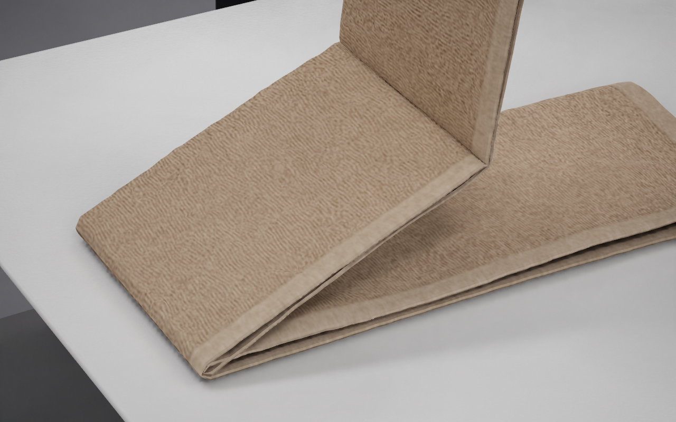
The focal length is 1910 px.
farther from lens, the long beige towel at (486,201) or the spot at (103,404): the spot at (103,404)
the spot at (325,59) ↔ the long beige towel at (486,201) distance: 13.2 cm
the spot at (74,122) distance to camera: 127.5 cm
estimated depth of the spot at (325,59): 116.2 cm
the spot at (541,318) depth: 109.1 cm
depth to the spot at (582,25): 141.6 cm
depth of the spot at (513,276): 112.0 cm
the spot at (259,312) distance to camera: 103.6 cm
